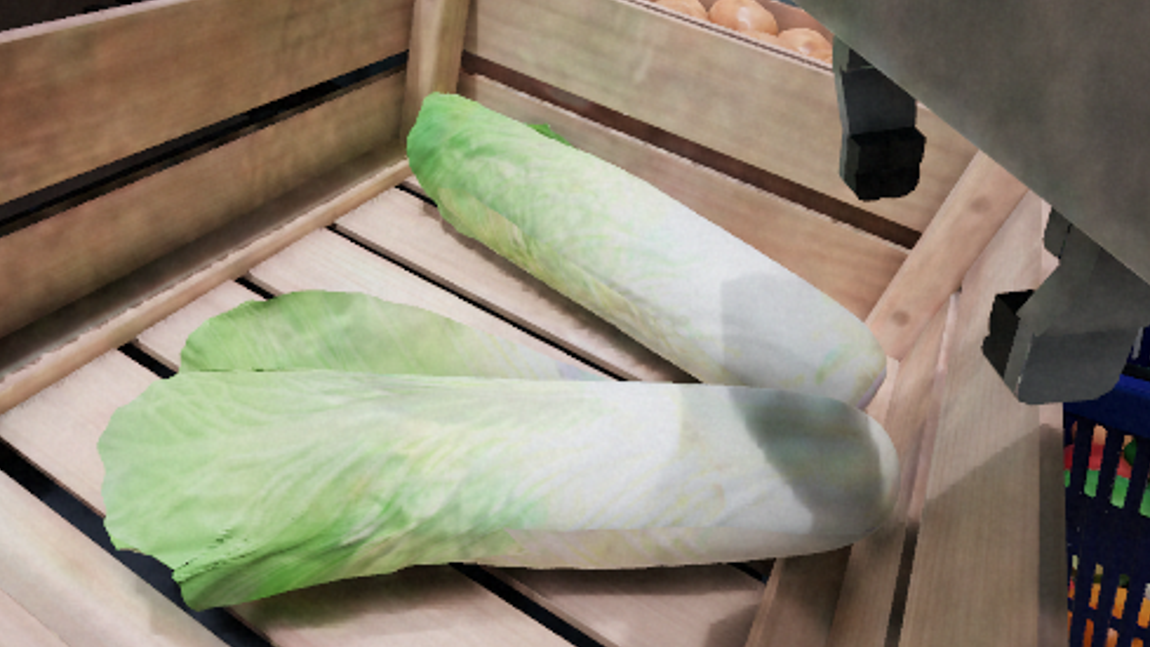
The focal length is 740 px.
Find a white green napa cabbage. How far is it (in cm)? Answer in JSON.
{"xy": [339, 459], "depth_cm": 24.4}
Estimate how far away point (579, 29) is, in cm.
45.6
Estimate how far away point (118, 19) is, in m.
0.31
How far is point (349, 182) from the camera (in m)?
0.48
